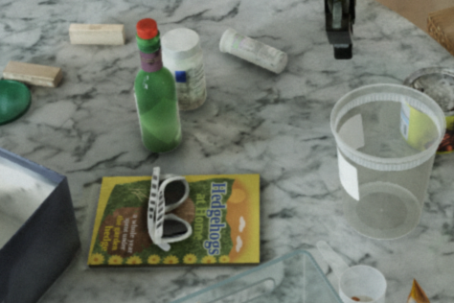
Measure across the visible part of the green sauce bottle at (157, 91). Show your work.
Actual size ≈ 4.9 cm
Endpoints: (134, 94), (176, 89)
Size in pixels = √((176 - 134)² + (94 - 89)²) = 42 px
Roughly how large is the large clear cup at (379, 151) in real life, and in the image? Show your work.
Actual size ≈ 16.4 cm
Endpoints: (357, 230), (399, 84)
Size in pixels = √((399 - 357)² + (230 - 84)²) = 152 px
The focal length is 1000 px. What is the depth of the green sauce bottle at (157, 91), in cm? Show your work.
Depth = focal length × actual size / size in pixels = 1000 × 4.9 / 42 = 116.7 cm
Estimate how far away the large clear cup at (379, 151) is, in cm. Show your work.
Depth = focal length × actual size / size in pixels = 1000 × 16.4 / 152 = 107.9 cm
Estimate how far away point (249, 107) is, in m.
1.253
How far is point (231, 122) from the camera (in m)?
1.235
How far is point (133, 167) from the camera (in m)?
1.188
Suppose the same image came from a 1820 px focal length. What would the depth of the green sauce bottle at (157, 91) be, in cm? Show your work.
Depth = focal length × actual size / size in pixels = 1820 × 4.9 / 42 = 212.3 cm
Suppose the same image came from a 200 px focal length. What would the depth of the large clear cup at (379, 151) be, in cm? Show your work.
Depth = focal length × actual size / size in pixels = 200 × 16.4 / 152 = 21.6 cm
